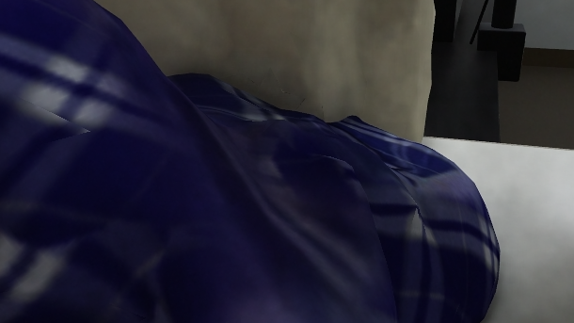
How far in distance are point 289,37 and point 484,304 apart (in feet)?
0.521

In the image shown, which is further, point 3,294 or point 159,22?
point 159,22

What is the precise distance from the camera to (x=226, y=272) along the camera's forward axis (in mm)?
141

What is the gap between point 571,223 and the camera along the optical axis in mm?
326

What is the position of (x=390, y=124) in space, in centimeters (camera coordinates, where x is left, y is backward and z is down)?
(-6.8, -37.6, -2.4)

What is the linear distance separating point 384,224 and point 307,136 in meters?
0.044

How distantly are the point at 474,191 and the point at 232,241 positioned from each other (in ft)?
0.581

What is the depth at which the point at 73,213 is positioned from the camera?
0.433ft

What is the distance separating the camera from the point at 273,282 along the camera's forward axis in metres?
0.142

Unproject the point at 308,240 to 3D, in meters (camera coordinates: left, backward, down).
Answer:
(-0.006, -0.166, 0.023)

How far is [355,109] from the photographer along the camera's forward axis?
0.355m

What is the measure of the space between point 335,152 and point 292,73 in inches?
3.62

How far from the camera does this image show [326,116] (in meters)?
0.321

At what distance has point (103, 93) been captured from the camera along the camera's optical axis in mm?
142

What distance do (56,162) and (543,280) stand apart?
0.241 meters

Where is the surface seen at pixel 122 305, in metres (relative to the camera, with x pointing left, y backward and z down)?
(0.041, -0.146, 0.036)

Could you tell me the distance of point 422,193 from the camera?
249 millimetres

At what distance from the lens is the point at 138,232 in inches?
5.63

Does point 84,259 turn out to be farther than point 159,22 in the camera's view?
No

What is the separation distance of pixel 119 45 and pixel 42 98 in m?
0.041
